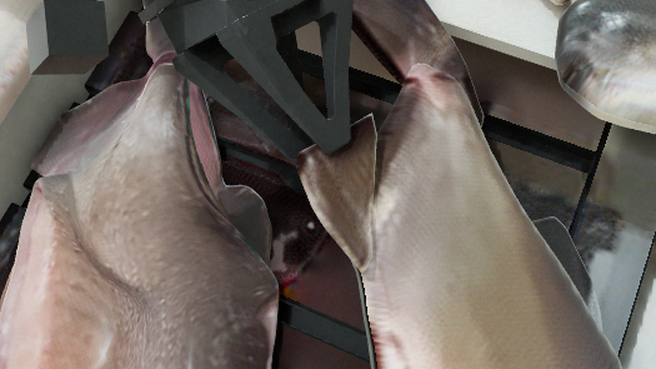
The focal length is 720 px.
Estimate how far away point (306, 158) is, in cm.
34.4
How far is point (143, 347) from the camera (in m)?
0.44
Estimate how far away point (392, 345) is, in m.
0.35
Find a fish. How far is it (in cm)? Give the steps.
Position in the image: (119, 298)
Edges: (7, 289), (278, 289)
Size in pixels = 278 - 7 = 271 px
Real size ~ 18.3 cm
Distance from the camera = focal length * real size / size in pixels = 720 * 18.3 / 271 = 48.6 cm
